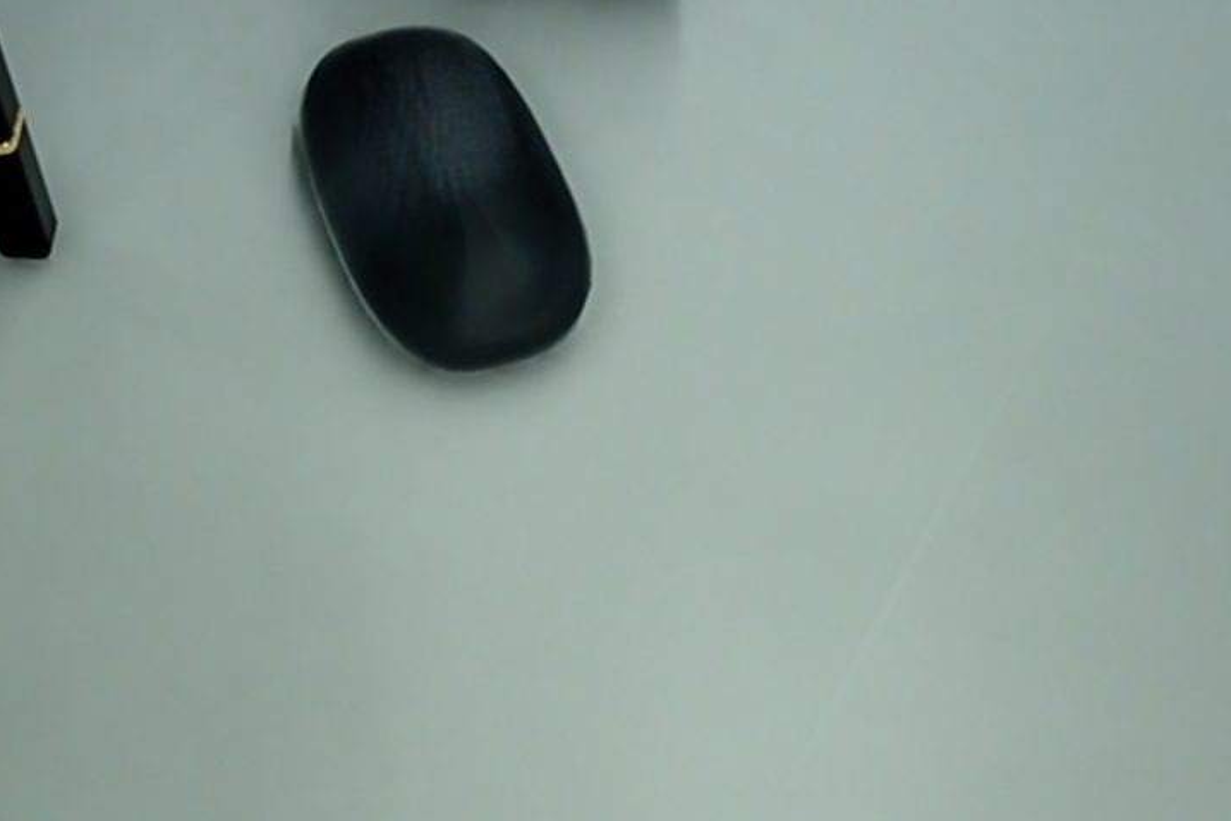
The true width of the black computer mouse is 5.8 centimetres.
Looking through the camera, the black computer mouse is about 37.6 centimetres away.
